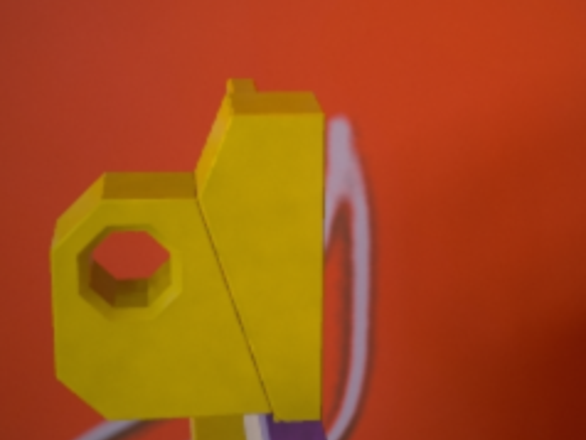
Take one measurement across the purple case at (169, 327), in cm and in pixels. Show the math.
Physical size ~ 3.2 cm
Endpoints: (54, 336), (321, 317)
Apparent size = sqrt((321 - 54)**2 + (336 - 317)**2) = 268 px
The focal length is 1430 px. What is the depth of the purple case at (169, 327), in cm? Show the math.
Depth = focal length * physical size / apparent size = 1430 * 3.2 / 268 = 17.1 cm
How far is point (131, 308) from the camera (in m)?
0.17
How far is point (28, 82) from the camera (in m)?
0.36
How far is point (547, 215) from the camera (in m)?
0.39
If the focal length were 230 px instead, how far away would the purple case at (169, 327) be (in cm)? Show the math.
Depth = focal length * physical size / apparent size = 230 * 3.2 / 268 = 2.7 cm
